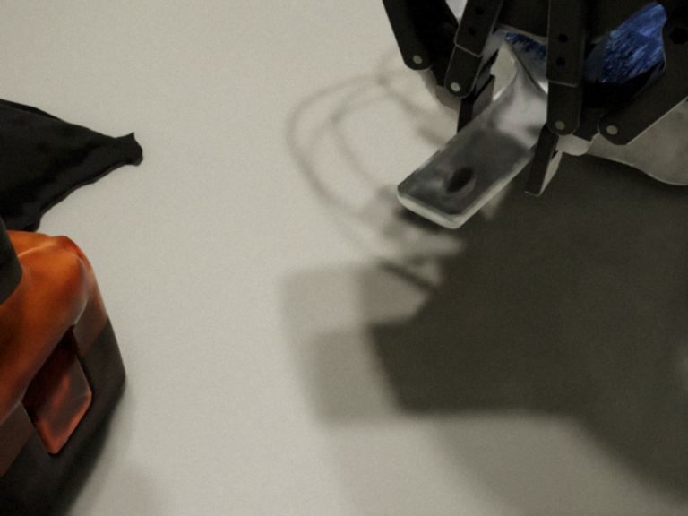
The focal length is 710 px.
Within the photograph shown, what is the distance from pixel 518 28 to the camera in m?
0.255

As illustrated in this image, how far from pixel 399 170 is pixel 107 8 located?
0.236m

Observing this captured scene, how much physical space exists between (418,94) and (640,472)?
0.242 meters

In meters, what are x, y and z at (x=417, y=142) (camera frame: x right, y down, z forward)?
(0.040, -0.062, 0.382)

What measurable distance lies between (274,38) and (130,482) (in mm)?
298

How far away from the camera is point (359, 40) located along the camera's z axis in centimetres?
45.1

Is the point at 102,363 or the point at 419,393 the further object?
the point at 419,393

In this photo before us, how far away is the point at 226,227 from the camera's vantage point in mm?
329

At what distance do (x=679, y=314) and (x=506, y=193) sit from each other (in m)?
0.099

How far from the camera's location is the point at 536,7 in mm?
244

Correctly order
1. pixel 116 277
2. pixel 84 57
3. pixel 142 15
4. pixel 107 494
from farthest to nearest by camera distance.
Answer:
1. pixel 142 15
2. pixel 84 57
3. pixel 116 277
4. pixel 107 494

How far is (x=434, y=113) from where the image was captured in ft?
1.318

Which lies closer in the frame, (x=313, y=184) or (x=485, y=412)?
(x=485, y=412)

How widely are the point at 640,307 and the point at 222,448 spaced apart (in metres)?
0.188

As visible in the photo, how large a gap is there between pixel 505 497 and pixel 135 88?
0.293 metres

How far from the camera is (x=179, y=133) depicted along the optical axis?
37.5 centimetres

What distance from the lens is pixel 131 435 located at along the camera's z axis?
0.254m

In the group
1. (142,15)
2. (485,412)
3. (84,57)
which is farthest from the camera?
(142,15)

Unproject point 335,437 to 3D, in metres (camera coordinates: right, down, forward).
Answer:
(-0.003, 0.065, 0.259)

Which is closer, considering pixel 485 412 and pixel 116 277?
pixel 485 412

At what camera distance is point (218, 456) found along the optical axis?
0.822 ft

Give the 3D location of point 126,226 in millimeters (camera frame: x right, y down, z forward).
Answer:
(-100, -15, 326)

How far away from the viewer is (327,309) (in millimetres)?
299
